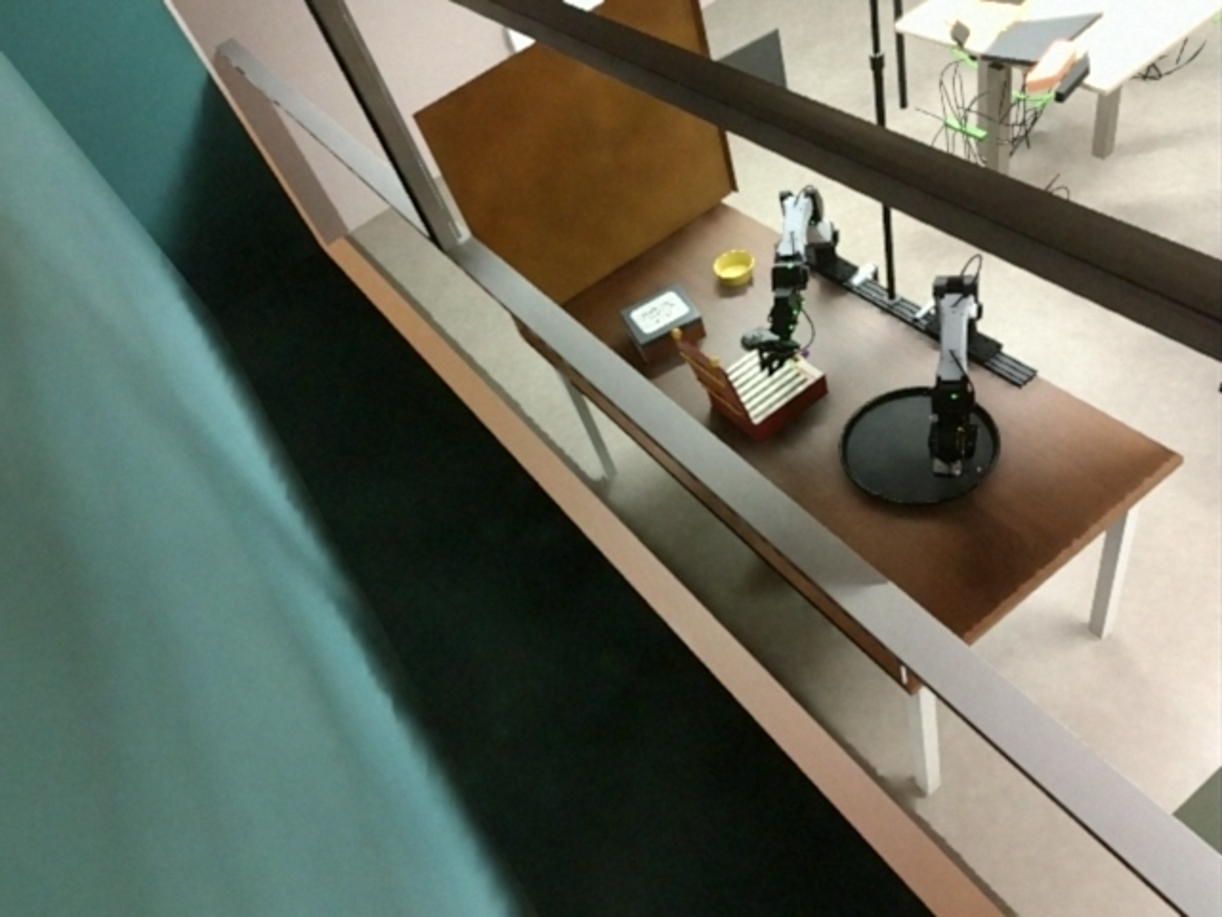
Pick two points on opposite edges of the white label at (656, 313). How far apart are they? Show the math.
True size ≈ 14.4 cm
Edges: (637, 324), (681, 301)
Apparent size = sqrt((681 - 637)^2 + (324 - 301)^2) = 50 px
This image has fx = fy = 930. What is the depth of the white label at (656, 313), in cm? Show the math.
Depth = focal length * true size / apparent size = 930 * 14.4 / 50 = 267.8 cm
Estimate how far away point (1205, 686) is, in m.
2.399
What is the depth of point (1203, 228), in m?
3.380
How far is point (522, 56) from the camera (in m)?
2.433
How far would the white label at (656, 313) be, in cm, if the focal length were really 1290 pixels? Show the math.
Depth = focal length * true size / apparent size = 1290 * 14.4 / 50 = 371.5 cm
